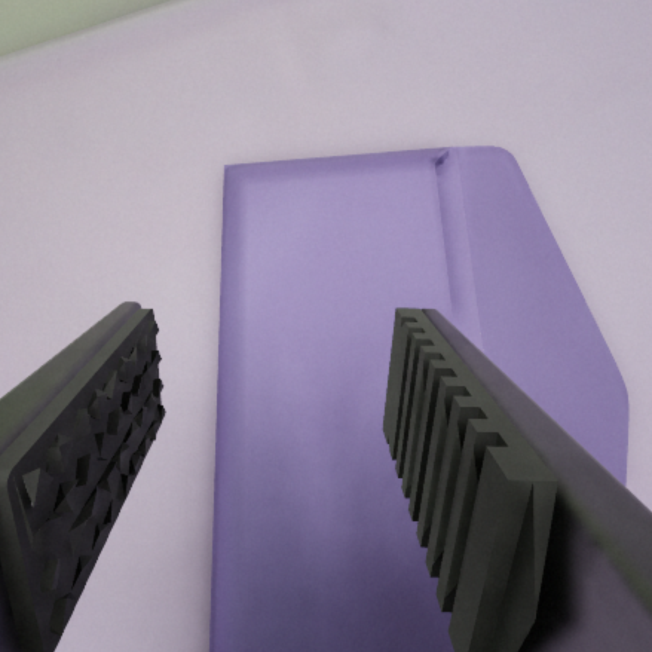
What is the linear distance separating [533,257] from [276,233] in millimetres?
108

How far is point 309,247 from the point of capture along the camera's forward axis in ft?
0.578

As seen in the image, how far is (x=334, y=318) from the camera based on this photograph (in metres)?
0.171

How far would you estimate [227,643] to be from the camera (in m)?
0.155

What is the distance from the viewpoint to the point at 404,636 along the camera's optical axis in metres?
0.153

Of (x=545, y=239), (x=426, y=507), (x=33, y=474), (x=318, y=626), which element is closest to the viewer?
(x=33, y=474)

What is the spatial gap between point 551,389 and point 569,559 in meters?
0.153

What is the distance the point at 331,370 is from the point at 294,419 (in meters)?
0.024

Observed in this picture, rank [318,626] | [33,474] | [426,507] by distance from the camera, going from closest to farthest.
[33,474] < [426,507] < [318,626]

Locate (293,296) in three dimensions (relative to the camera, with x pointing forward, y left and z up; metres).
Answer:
(0.173, 0.015, 0.014)

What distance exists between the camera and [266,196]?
7.12 inches

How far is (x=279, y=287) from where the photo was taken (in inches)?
6.84

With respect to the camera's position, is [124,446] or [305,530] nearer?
[124,446]

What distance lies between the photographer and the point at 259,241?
17.8cm

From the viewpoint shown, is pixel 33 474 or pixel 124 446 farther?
pixel 124 446

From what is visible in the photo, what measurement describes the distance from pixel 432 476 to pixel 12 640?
45 millimetres

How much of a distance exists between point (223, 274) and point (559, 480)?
16.4 centimetres

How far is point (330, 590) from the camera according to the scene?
0.156m

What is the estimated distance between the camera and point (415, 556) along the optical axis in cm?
15.6

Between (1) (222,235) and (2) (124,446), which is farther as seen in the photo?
(1) (222,235)

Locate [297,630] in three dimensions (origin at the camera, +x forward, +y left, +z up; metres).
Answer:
(0.154, 0.011, -0.103)

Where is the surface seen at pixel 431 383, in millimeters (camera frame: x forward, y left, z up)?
(54, -13, -7)
